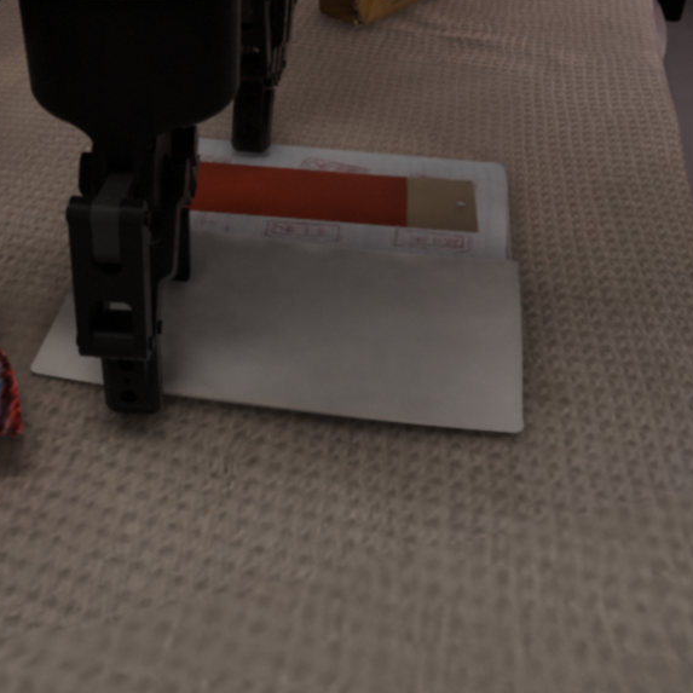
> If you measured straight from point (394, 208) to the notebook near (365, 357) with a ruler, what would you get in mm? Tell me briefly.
Around 149 mm.
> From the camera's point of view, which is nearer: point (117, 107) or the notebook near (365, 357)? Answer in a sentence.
I'd say point (117, 107).
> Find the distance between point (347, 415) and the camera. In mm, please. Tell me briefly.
397 mm or so.
